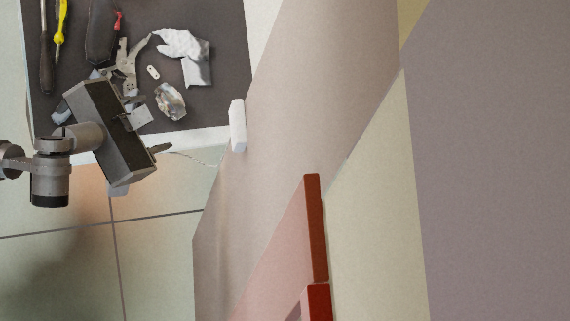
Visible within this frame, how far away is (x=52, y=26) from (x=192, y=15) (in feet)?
0.730

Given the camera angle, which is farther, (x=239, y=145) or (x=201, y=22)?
(x=201, y=22)

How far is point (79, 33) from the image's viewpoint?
4.507 m

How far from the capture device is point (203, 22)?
14.857ft

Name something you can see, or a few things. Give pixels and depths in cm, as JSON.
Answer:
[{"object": "yellow small screwdriver", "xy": [60, 8], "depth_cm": 449.1}, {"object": "crumpled white tissue", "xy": [190, 47], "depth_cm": 450.7}, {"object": "black handled screwdriver", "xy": [45, 66], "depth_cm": 447.0}, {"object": "grey handled wire stripper", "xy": [129, 70], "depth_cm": 449.3}]

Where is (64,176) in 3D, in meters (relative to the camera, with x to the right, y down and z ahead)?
(-0.316, 0.022, 4.103)

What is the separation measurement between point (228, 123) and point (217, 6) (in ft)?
0.623

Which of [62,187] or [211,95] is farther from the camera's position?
[211,95]

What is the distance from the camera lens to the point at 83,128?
13.667 ft

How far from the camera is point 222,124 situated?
4501 millimetres

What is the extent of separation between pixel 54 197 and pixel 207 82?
489mm

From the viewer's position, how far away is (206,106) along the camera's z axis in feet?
14.775

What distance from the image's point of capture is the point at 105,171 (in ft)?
13.891

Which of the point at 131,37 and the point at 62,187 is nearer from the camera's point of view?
the point at 62,187

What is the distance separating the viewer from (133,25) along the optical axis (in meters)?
4.517

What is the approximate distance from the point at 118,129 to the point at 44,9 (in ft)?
1.120

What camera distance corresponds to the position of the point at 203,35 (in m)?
4.525

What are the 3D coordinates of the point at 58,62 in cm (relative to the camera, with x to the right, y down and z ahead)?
(-35.6, -15.3, 449.5)
